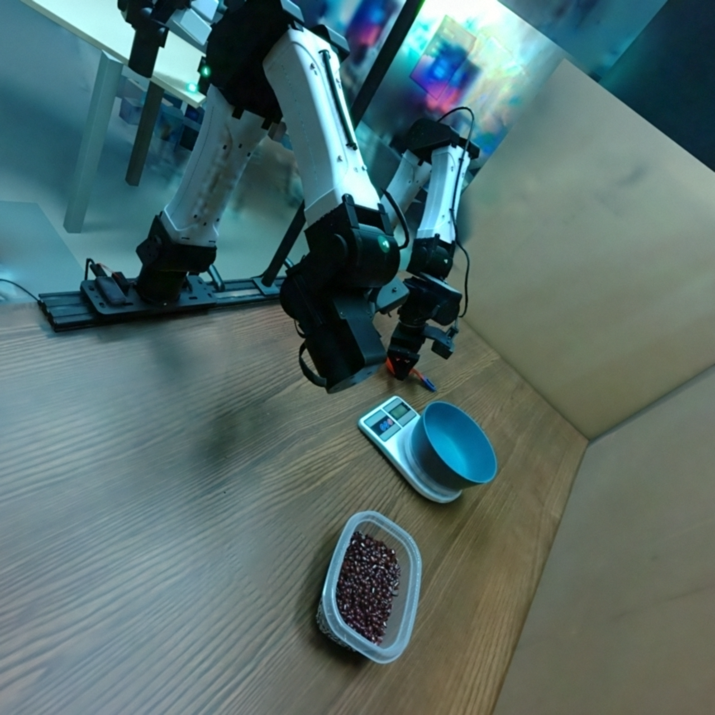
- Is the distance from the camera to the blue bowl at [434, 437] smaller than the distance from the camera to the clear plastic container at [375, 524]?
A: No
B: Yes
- A
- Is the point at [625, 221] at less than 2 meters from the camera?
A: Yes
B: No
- A
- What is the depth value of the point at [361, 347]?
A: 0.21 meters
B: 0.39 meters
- B
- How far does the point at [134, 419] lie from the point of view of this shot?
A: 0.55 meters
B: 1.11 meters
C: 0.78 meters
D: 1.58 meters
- A
